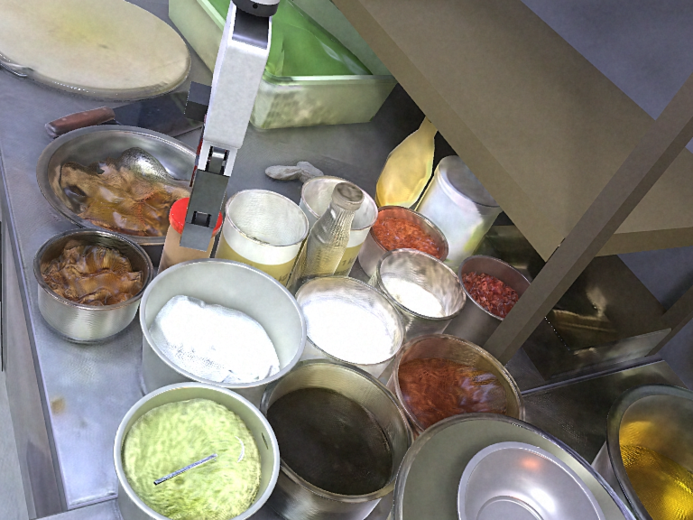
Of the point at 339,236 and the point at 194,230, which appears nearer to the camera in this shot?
the point at 194,230

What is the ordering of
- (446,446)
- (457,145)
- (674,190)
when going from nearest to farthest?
(446,446) → (457,145) → (674,190)

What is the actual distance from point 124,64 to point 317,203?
50.0 centimetres

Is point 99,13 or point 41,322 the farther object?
point 99,13

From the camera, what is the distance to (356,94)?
4.454ft

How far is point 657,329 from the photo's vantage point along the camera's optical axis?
114.4cm

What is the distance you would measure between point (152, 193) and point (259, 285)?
0.284 meters

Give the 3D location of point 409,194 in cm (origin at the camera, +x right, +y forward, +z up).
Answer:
(11.0, 119.6, 11.5)

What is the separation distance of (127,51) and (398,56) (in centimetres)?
56.7

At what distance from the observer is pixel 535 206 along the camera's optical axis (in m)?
0.833

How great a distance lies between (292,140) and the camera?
1306 millimetres

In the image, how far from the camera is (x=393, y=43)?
104.3 cm

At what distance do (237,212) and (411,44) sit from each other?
38.1cm

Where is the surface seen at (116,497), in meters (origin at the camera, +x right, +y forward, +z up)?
(-0.239, 0.709, -0.248)

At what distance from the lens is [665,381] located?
1.179 metres

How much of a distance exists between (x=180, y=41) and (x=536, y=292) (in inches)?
36.62

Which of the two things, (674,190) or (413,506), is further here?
(674,190)

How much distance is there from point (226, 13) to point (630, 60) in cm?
78.2

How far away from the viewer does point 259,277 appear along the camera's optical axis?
0.867 m

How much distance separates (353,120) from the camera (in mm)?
1426

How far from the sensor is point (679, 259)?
1198mm

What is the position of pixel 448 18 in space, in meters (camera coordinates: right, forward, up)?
(0.179, 1.198, 0.426)

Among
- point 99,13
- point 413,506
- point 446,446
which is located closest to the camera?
point 413,506
